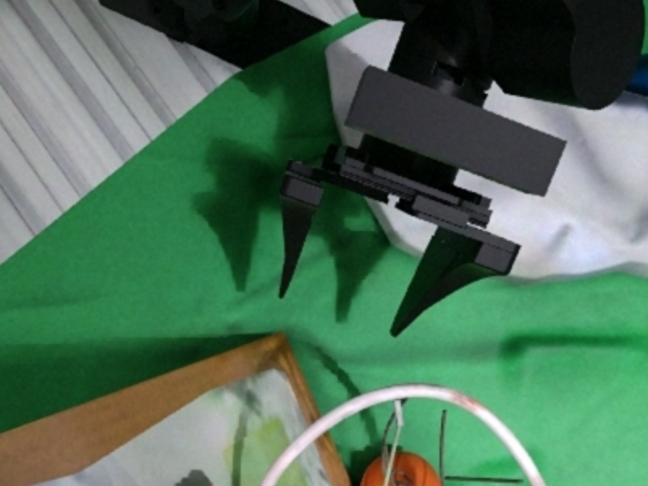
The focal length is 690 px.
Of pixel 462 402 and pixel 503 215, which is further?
pixel 503 215

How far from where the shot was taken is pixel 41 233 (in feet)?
1.75

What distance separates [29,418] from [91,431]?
0.26 metres

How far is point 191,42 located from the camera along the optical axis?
1.910 ft

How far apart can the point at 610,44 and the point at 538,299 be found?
0.949 feet

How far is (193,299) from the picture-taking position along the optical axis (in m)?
0.53

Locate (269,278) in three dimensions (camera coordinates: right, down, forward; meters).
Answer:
(-0.043, 0.028, 0.542)

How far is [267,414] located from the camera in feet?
1.42

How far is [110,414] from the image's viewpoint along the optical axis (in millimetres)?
298

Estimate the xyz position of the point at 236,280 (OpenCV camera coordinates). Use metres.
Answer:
(-0.069, 0.029, 0.540)

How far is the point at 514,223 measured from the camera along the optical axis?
0.55m

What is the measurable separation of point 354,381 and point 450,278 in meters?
0.18

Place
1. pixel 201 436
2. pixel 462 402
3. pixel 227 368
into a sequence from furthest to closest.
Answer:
pixel 227 368
pixel 201 436
pixel 462 402

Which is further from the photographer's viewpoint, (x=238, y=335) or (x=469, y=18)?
(x=238, y=335)

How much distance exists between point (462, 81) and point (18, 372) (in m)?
0.38

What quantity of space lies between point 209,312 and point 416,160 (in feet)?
0.80

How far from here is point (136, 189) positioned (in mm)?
548

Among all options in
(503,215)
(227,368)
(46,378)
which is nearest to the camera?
(227,368)

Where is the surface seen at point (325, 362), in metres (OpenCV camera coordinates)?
(0.001, 0.093, 0.532)

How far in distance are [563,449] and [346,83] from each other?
34.1cm

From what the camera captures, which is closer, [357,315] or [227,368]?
[227,368]

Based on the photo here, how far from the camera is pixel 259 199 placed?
55.5cm

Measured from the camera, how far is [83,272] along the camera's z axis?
530 mm
